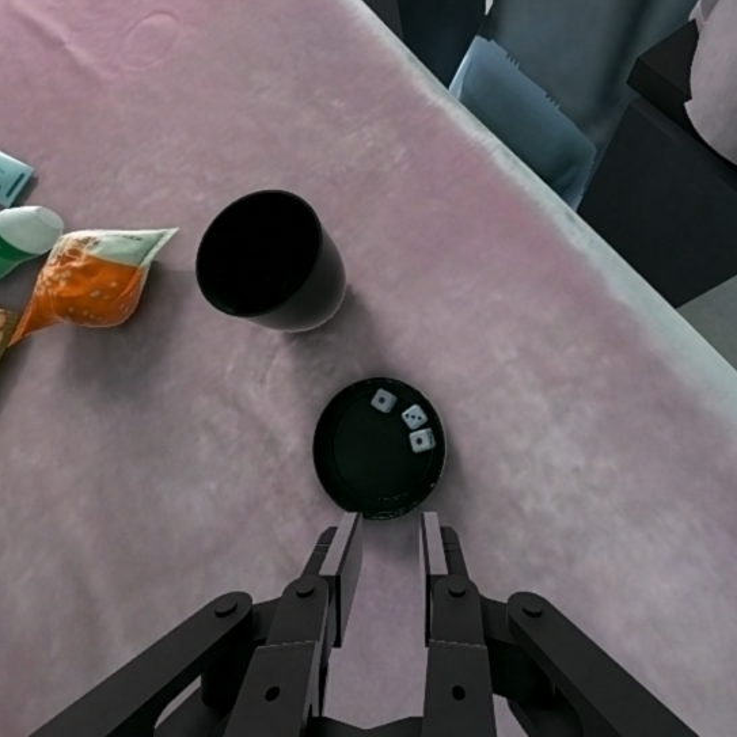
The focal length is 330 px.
nearer jaws pixel (555, 468) vs pixel (713, 182) = Pixel (555, 468).
pixel (52, 504) fingertip range = 28.8 cm.
